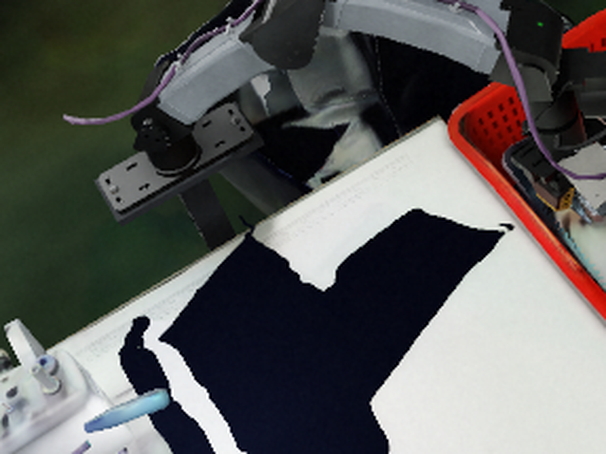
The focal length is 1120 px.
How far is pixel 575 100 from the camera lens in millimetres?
1163

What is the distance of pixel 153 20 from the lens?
2.77 meters

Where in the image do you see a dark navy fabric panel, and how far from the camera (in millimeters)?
(279,423), 1252 millimeters

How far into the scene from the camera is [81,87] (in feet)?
8.84

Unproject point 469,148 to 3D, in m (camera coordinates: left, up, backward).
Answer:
(-0.209, 0.098, -1.381)

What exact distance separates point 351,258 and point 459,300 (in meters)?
0.14

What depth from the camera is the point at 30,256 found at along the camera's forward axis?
96.75 inches

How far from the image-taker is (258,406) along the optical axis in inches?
49.95

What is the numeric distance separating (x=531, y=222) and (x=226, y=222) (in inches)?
18.13

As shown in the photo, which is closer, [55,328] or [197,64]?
[197,64]

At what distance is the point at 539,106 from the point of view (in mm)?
1149

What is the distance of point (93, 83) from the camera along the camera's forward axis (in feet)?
8.84

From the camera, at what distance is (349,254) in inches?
53.15

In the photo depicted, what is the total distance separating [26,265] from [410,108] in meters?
0.89

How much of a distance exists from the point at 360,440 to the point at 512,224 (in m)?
0.32

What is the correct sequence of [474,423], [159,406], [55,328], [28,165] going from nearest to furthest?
[159,406] < [474,423] < [55,328] < [28,165]

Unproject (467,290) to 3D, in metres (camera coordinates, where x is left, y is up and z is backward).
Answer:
(-0.192, -0.074, -1.287)
